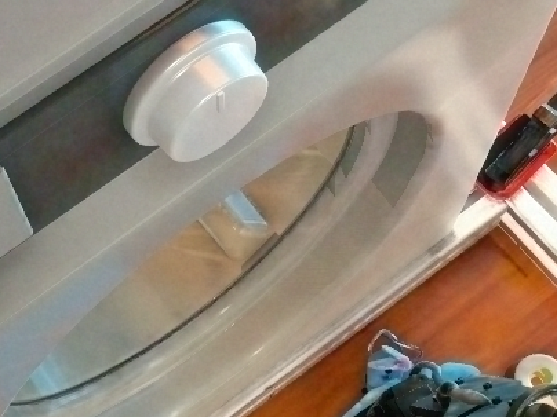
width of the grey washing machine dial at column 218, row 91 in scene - 1.9 inches.
